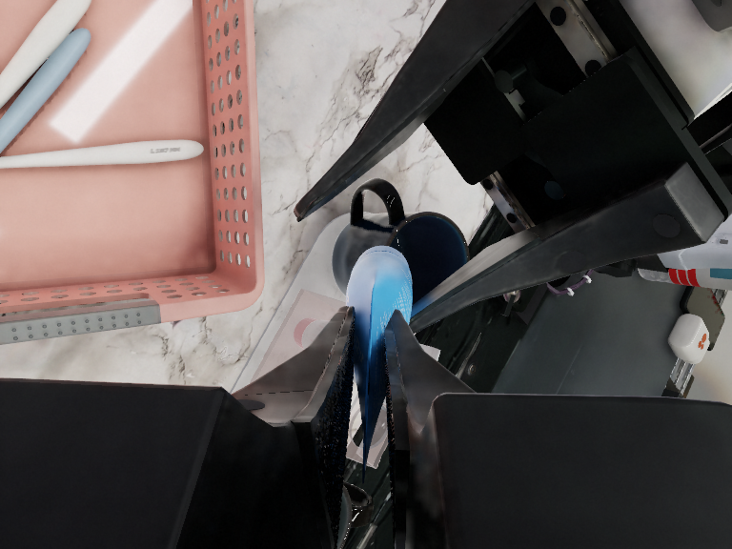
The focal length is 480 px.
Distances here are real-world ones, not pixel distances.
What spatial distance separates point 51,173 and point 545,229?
11.92 inches

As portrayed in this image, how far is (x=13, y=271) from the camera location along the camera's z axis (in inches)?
12.08

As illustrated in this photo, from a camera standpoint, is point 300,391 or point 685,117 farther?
point 685,117

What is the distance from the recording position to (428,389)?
0.275 feet

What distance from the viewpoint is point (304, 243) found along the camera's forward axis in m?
0.42

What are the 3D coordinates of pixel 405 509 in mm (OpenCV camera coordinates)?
(7, 42, 87)

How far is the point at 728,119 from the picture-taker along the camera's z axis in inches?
8.64

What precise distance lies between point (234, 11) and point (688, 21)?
0.25 m

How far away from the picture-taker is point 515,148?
19.9 centimetres

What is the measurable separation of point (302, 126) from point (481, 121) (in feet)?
0.76

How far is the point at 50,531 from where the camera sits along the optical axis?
2.8 centimetres

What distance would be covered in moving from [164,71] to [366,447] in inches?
12.77

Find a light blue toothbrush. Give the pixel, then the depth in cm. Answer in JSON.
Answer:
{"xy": [60, 63], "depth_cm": 29.6}

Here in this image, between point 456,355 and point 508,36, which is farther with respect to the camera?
point 456,355

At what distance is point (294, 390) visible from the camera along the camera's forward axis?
83mm

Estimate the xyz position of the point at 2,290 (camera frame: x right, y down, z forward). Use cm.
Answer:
(-22.8, 1.0, 30.3)

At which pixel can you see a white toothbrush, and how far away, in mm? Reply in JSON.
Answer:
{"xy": [42, 42], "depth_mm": 292}

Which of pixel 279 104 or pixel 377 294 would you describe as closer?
pixel 377 294

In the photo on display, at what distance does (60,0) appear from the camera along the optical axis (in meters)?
0.30

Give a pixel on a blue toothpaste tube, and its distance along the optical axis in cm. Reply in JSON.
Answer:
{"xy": [385, 285], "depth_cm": 13.7}
